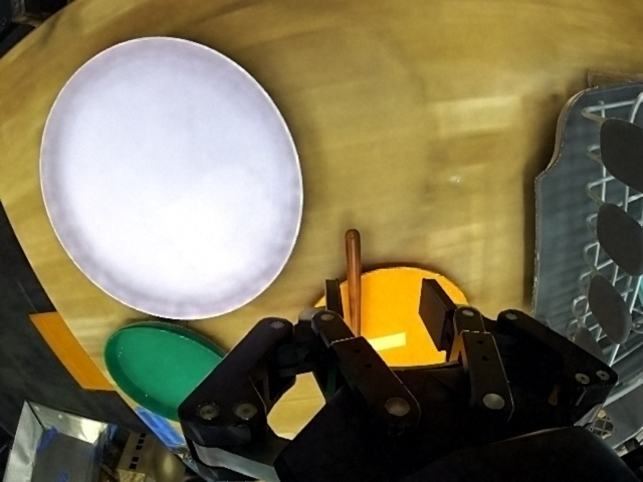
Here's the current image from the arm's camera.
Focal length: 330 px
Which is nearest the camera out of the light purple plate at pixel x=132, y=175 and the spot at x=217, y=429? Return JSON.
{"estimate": "spot at x=217, y=429"}
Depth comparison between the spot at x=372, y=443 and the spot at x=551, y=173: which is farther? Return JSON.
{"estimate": "spot at x=551, y=173"}
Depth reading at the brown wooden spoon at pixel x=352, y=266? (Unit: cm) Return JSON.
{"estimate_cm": 26.2}
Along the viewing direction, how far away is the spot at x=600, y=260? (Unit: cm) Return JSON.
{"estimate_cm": 26.2}
